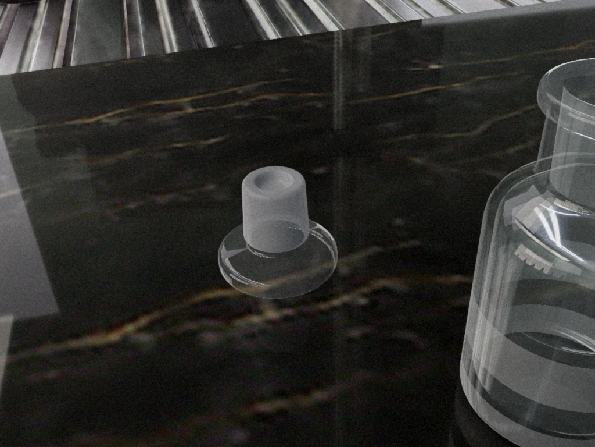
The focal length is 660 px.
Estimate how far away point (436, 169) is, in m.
0.26
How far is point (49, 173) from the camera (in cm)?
26.6
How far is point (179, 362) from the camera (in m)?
0.18
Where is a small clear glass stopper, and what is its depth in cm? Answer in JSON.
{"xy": [278, 206], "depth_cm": 19.0}
